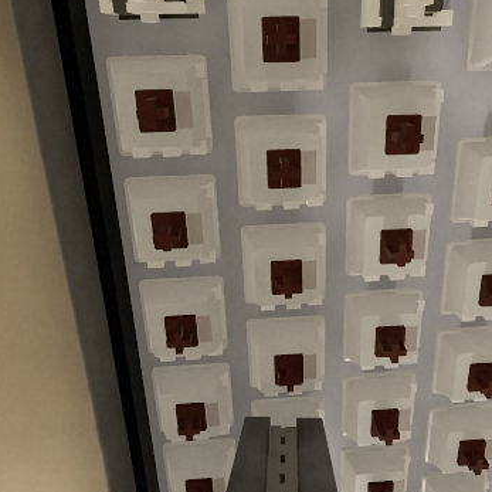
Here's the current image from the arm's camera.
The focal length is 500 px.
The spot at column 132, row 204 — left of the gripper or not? yes
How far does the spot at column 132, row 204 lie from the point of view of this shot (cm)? 8.0 cm
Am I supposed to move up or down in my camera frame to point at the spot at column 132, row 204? up
